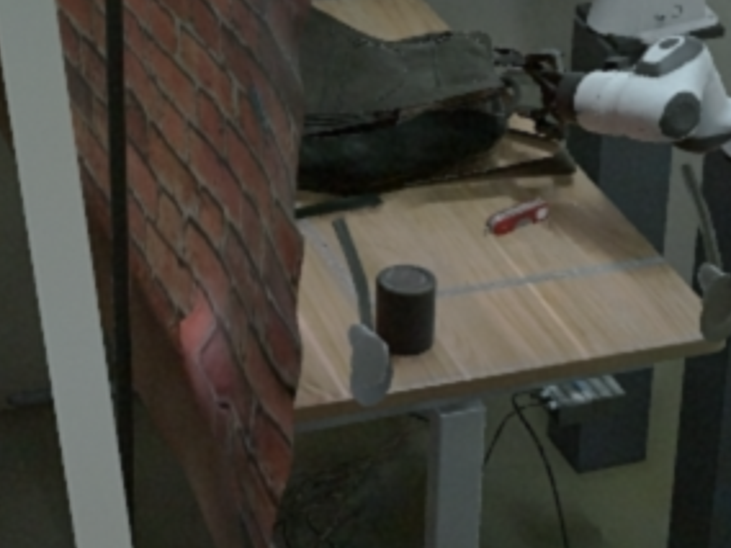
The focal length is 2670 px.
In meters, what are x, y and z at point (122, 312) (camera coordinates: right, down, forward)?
(-0.322, 0.051, 3.538)

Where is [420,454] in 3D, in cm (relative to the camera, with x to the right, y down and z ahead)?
(10.4, 33.8, 501.6)

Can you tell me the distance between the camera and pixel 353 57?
4.174 meters

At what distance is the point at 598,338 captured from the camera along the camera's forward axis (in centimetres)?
370.0

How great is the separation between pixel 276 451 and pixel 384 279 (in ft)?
1.238

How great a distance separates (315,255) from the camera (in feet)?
12.751

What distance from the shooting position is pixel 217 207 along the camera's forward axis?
11.547 ft

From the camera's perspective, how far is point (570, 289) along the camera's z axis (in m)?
3.817

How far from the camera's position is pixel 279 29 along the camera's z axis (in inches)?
119.32

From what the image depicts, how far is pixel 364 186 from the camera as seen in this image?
4026 mm

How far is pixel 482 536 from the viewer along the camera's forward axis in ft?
15.706

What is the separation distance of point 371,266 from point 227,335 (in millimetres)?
436

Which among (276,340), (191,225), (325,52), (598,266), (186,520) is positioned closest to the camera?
(276,340)

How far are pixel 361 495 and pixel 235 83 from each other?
167.7 cm

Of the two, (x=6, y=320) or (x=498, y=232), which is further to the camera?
(x=6, y=320)

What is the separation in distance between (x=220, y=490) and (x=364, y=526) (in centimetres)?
129.8

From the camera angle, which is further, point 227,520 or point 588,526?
point 588,526
